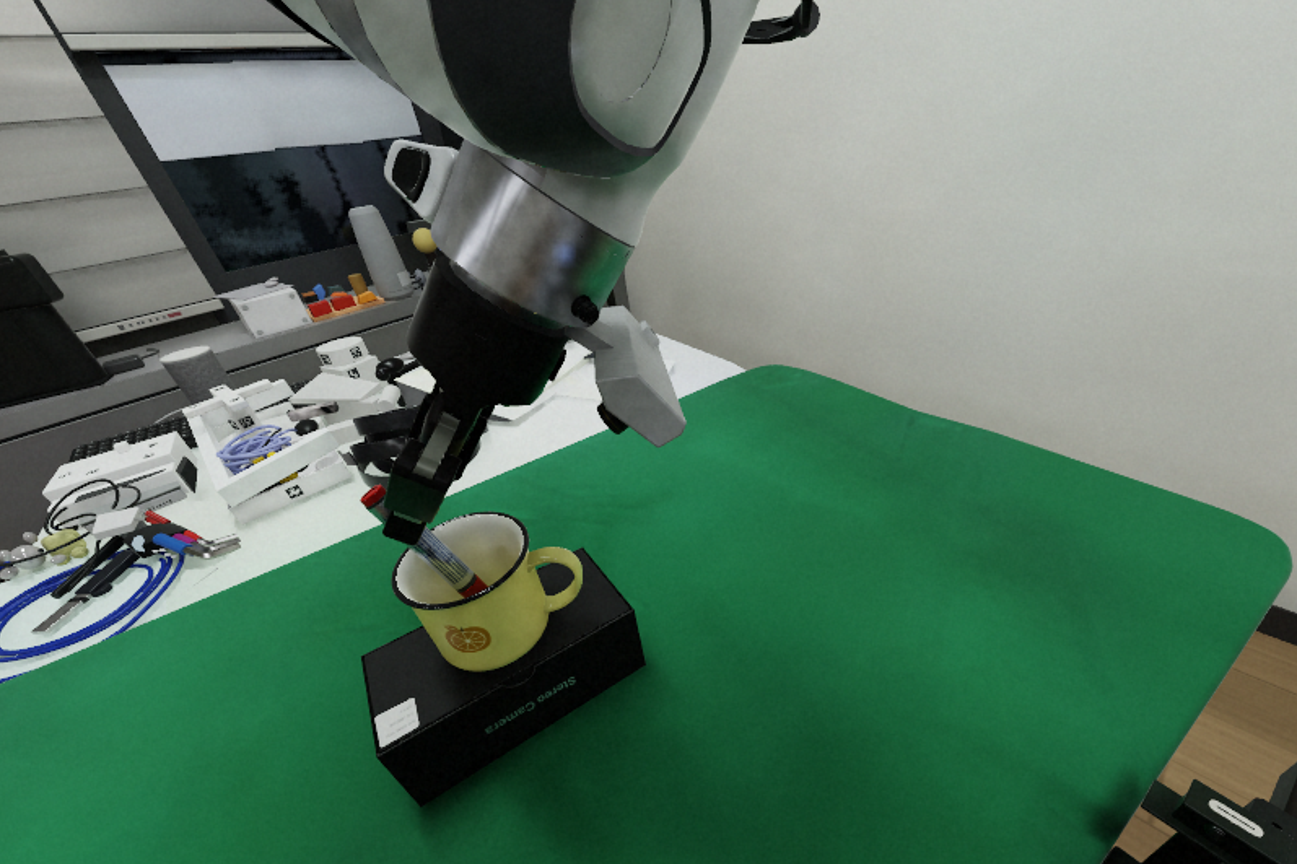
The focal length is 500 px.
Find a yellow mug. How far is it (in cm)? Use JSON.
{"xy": [485, 632], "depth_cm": 34.1}
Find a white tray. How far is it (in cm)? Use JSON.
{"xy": [318, 474], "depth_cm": 79.0}
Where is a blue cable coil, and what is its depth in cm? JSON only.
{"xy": [2, 617], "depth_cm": 62.2}
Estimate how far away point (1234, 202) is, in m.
0.888
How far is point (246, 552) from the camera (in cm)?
69.3
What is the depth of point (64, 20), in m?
1.205
